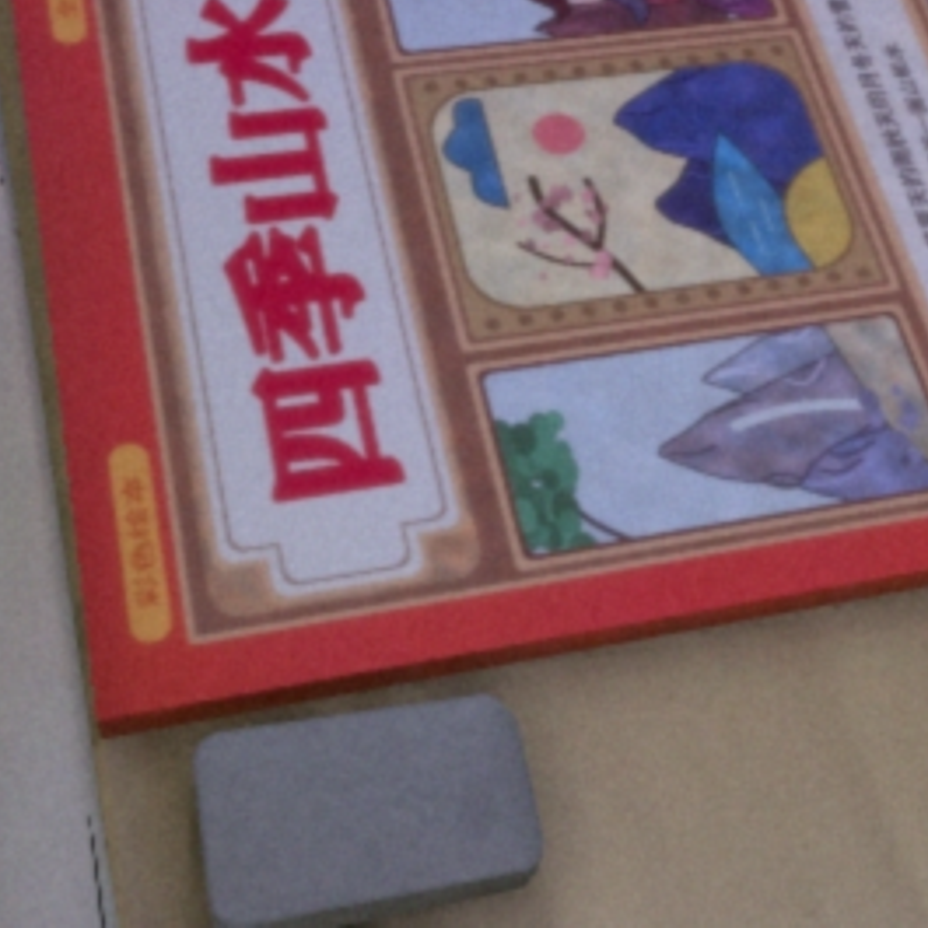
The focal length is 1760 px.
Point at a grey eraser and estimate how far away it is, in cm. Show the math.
Location: (274, 856)
Endpoints: (199, 840), (531, 793)
Size in the image = √((531 − 199)² + (840 − 793)²) = 335 px
Actual size ≈ 4.2 cm
Depth = focal length × actual size / size in the image = 1760 × 4.2 / 335 = 22.1 cm
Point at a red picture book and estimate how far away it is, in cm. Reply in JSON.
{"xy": [814, 106], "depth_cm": 29.4}
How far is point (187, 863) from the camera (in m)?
0.224
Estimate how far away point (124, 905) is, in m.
0.220
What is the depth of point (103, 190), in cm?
26.9
